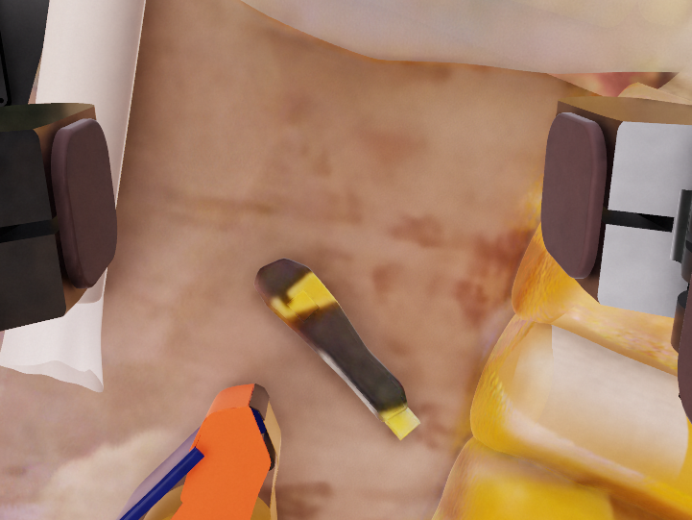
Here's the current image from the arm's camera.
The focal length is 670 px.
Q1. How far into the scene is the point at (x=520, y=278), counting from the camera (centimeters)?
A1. Close to 40.7 cm.

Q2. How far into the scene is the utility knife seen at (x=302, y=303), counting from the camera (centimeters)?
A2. Close to 41.0 cm.

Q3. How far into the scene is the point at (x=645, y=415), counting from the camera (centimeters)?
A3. Close to 34.9 cm.

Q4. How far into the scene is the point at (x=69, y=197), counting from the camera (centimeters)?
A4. Close to 11.5 cm.

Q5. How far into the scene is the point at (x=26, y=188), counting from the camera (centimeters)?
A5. Close to 11.0 cm.

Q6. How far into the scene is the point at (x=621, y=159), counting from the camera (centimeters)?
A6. Close to 11.2 cm.

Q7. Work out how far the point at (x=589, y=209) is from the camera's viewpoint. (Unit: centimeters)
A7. 11.8 cm or so.

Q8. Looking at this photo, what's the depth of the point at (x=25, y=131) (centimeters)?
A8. Looks like 10.7 cm.

